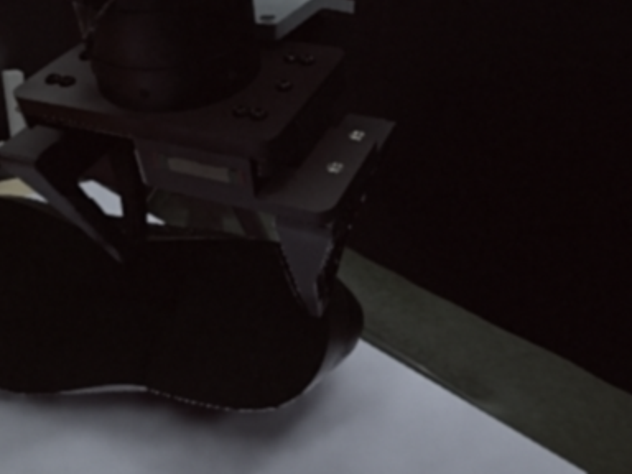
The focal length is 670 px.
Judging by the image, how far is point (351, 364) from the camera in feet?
1.357

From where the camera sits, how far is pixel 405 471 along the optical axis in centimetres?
33.5

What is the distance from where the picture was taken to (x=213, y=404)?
1.013 feet

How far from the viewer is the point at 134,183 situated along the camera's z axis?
30.0 cm

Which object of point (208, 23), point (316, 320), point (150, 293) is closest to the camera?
point (208, 23)

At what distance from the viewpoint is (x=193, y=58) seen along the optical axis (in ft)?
0.669

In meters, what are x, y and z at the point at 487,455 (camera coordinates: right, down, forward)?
(0.090, 0.114, 0.350)

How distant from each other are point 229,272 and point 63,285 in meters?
0.100

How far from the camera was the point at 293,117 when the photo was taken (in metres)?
0.208

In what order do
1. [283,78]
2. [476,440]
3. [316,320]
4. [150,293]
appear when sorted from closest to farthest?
[283,78] < [316,320] < [150,293] < [476,440]

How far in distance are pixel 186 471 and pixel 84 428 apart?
0.063 metres

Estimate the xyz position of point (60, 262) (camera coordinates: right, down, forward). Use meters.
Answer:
(-0.134, 0.013, 0.349)

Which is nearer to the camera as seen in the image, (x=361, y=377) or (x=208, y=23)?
(x=208, y=23)

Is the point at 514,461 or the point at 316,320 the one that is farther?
the point at 514,461

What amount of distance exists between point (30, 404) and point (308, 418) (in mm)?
152

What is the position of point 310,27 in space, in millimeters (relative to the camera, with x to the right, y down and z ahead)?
(-2, -85, 272)

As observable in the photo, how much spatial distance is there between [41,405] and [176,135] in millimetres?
221

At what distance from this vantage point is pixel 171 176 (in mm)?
220

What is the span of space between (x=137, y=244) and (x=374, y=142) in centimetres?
13.4

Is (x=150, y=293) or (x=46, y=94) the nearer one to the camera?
(x=46, y=94)

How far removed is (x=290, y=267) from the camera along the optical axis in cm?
24.0

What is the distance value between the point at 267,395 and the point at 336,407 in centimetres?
8.7

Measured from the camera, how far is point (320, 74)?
0.227m
